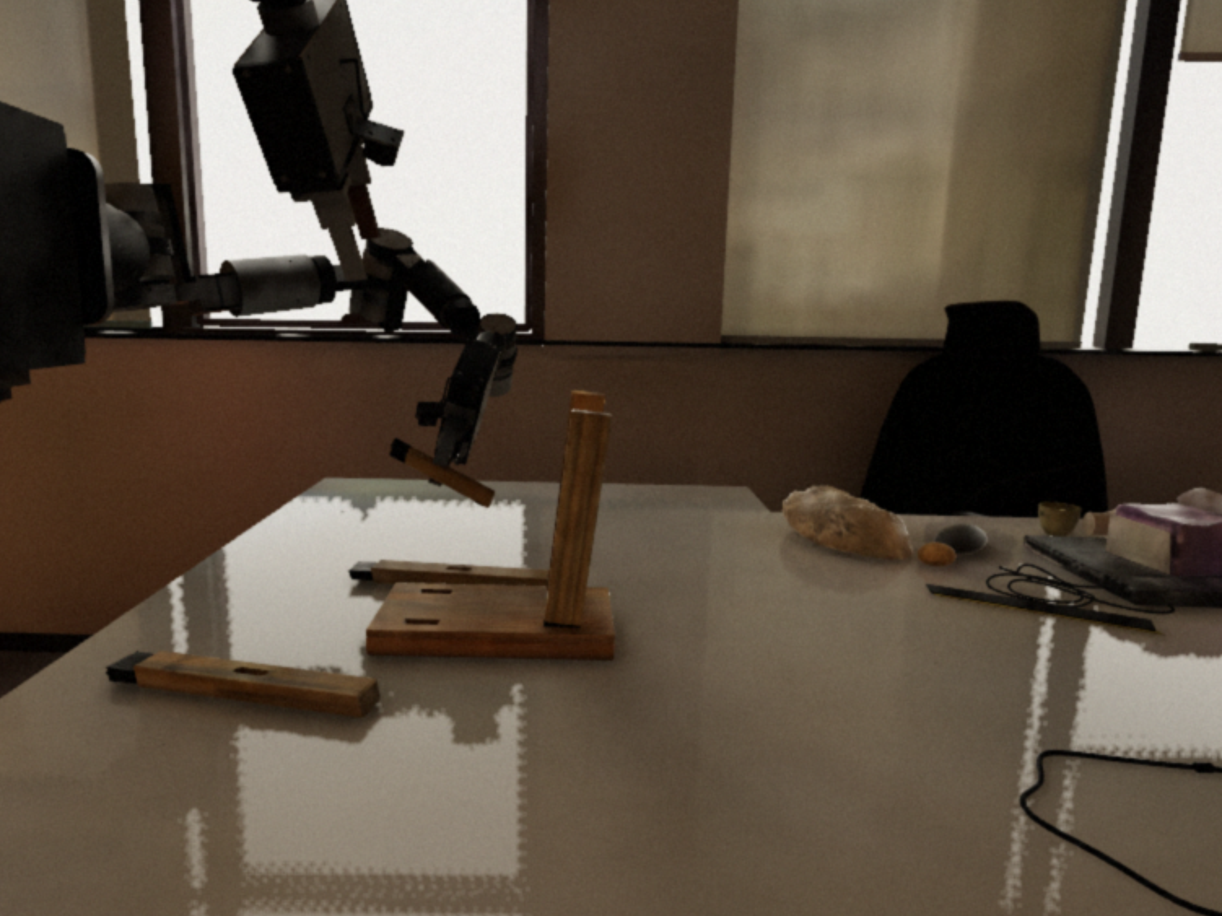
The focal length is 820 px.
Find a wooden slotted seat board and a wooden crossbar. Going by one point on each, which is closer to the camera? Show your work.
Wooden slotted seat board: pixel (433, 609), depth ≈ 81.8 cm
Wooden crossbar: pixel (446, 479), depth ≈ 96.8 cm
Compare the depths: 81.8 < 96.8
Answer: wooden slotted seat board
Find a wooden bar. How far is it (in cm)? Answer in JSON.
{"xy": [350, 702], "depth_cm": 64.7}
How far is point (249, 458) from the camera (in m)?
2.390
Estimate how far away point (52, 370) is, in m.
2.357
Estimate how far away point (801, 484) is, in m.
2.361
